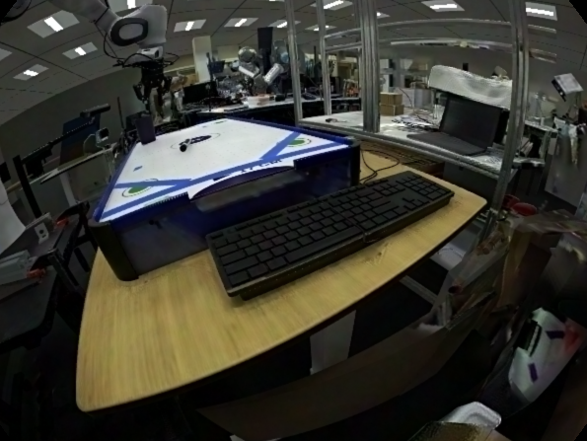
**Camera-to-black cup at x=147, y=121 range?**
Around 857 mm.

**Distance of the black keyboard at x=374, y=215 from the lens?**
I'd say 352 mm.

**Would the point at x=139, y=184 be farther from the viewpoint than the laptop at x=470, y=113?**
no

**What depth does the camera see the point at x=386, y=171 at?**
That's 581 mm.

